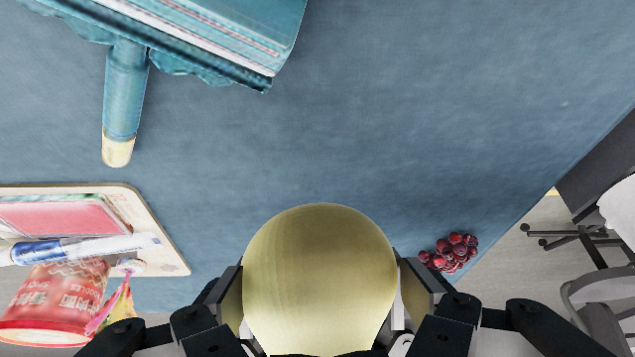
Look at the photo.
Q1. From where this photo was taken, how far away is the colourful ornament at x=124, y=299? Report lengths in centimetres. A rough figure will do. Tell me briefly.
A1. The estimated depth of the colourful ornament at x=124, y=299 from the camera is 46 cm.

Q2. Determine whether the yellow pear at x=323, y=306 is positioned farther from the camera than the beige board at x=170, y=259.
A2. Nope.

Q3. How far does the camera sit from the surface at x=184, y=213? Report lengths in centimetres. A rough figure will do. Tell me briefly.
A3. The surface at x=184, y=213 sits 41 cm from the camera.

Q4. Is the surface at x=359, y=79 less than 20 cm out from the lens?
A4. Nope.

